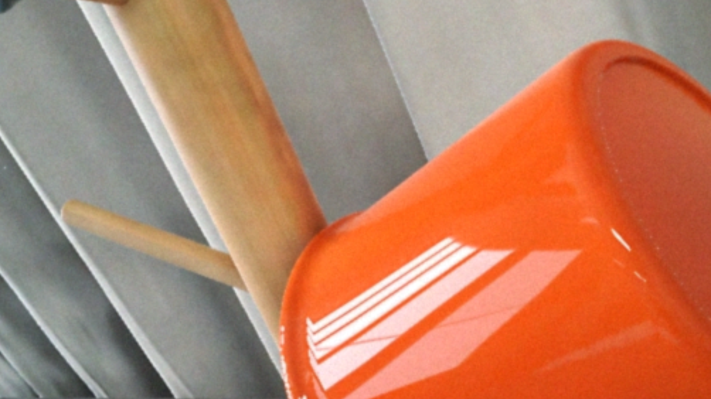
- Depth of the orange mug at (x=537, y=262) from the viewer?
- Approximately 8.5 centimetres
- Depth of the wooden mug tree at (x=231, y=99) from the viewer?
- Approximately 13.0 centimetres
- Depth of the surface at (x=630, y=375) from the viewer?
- Approximately 8.0 centimetres
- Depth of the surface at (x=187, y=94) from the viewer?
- Approximately 12.8 centimetres
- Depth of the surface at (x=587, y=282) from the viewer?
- Approximately 8.1 centimetres
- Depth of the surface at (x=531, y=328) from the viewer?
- Approximately 8.6 centimetres
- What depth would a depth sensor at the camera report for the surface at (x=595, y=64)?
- Approximately 9.7 centimetres
